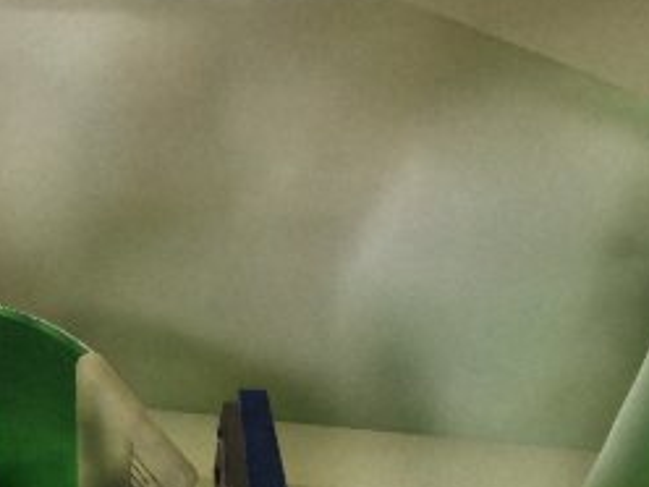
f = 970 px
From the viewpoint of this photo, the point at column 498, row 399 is 27.4 cm away.
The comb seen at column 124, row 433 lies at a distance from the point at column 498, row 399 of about 14.6 cm.
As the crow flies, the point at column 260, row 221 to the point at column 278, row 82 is 3.9 cm.
